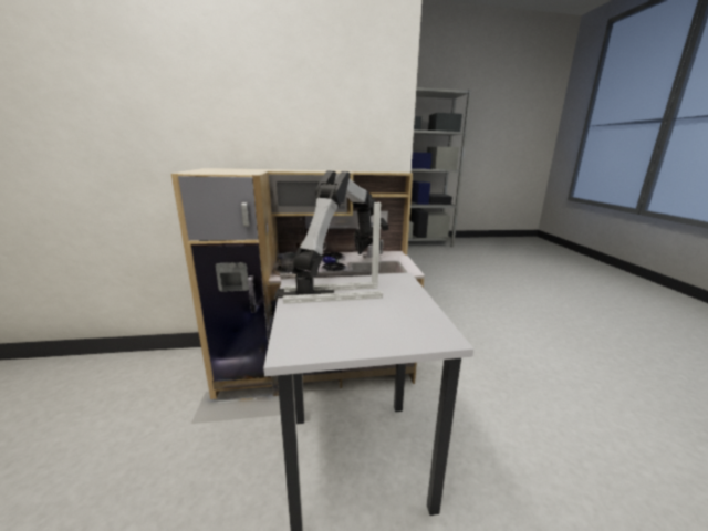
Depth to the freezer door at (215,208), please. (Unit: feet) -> It's about 4.1ft away.
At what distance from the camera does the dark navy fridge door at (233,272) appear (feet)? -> 4.6ft or so.
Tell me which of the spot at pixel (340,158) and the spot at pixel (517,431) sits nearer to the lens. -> The spot at pixel (517,431), it seems.
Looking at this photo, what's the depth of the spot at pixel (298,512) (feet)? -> 3.1ft, roughly.
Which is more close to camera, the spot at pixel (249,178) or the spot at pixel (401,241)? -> Going with the spot at pixel (249,178).
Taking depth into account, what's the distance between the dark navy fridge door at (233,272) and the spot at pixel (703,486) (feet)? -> It's about 6.4ft.
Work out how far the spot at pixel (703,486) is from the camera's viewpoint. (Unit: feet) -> Roughly 3.6ft from the viewpoint.
